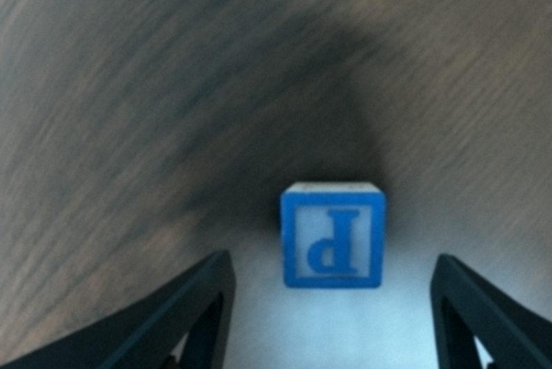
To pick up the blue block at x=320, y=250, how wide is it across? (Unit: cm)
Width-wise, the blue block at x=320, y=250 comes in at 3.0 cm.
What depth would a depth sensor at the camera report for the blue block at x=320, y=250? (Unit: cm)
Looking through the camera, the blue block at x=320, y=250 is about 9.4 cm away.
